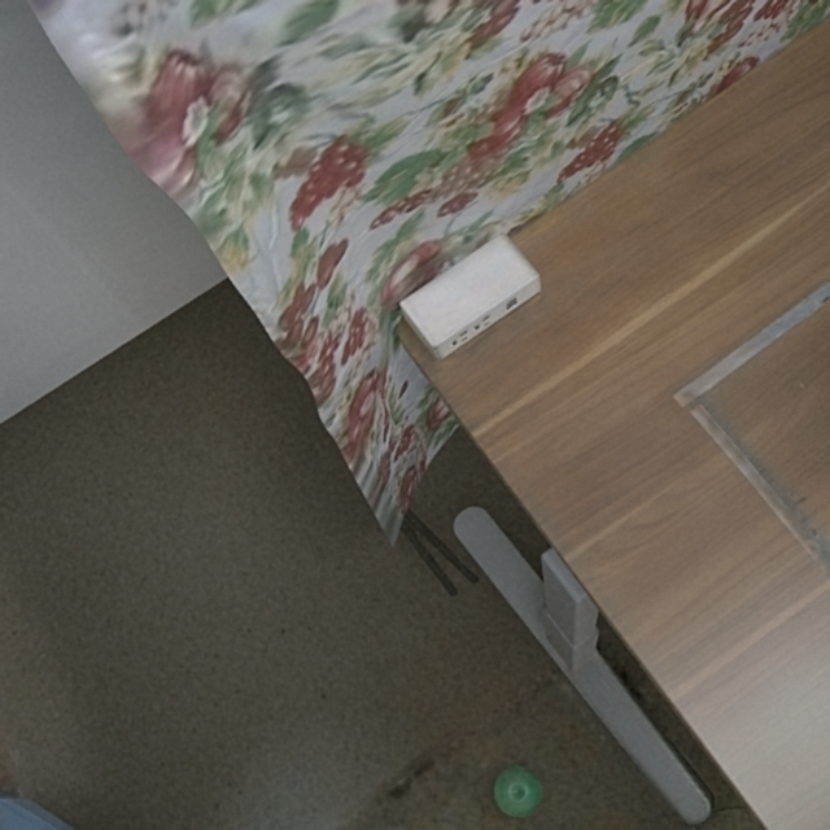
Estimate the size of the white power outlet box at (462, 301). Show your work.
Real span ≈ 14.8 cm
Endpoints: (416, 334), (526, 258)
Apparent span = sqrt((526 - 416)^2 + (334 - 258)^2) = 134 px
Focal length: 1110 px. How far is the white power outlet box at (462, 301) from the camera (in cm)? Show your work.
Depth = focal length * real span / apparent span = 1110 * 14.8 / 134 = 122.6 cm
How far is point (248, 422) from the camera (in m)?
2.207
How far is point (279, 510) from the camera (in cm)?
214.3
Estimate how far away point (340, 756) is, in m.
1.989
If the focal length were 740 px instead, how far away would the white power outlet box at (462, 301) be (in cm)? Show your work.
Depth = focal length * real span / apparent span = 740 * 14.8 / 134 = 81.7 cm
